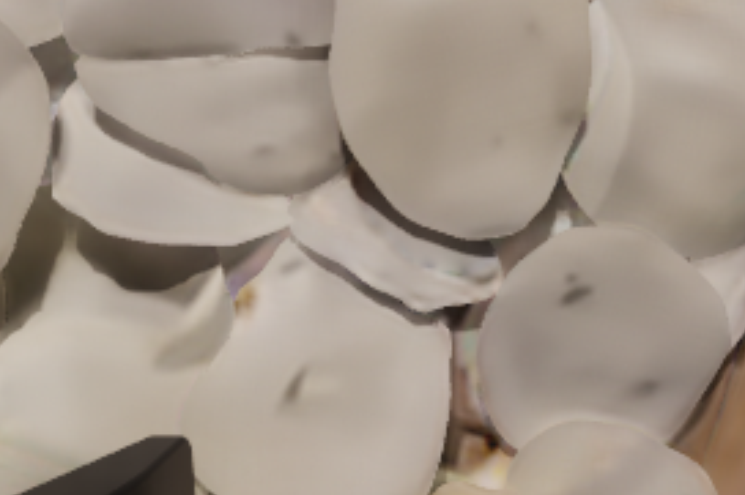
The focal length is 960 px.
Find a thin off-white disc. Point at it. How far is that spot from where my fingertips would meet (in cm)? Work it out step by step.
Where the fingertips would meet: pixel (578, 485), depth ≈ 11.1 cm
Thin off-white disc: pixel (491, 58), depth ≈ 14.9 cm
Ahead = object depth - fingertip depth = 14.9 - 11.1 = 3.8 cm
Right of the fingertips ≈ -1.1 cm
Down from the fingertips ≈ -5.8 cm
Straight-line distance = √(ahead² + right² + down²) = √(3.8² + (-1.1)² + (-5.8)²) = 7.0 cm
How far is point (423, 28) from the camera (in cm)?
14.5
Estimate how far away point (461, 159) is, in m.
0.152
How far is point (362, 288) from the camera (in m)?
0.155
